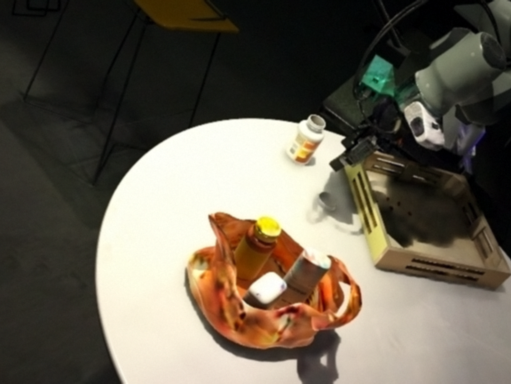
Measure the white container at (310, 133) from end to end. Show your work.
Physical span ≈ 10.4 cm
Edges: (293, 161), (320, 116)
Span in the image = √((320 - 293)² + (161 - 116)²) = 52 px
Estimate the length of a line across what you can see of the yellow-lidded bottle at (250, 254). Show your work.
Physical span ≈ 4.8 cm
Edges: (237, 246), (264, 263)
Span in the image = √((264 - 237)² + (263 - 246)²) = 32 px
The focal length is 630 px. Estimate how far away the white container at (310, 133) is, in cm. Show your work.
Distance from the camera = focal length · physical span / span in the image = 630 · 10.4 / 52 = 126.0 cm
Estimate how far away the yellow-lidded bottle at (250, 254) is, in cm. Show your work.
Distance from the camera = focal length · physical span / span in the image = 630 · 4.8 / 32 = 94.5 cm
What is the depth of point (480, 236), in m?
1.35
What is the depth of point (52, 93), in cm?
268.5
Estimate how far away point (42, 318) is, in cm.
195.3
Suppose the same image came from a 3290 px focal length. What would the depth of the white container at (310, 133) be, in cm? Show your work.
Distance from the camera = focal length · physical span / span in the image = 3290 · 10.4 / 52 = 658.0 cm
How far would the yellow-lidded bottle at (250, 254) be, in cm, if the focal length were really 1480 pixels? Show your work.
Distance from the camera = focal length · physical span / span in the image = 1480 · 4.8 / 32 = 222.0 cm
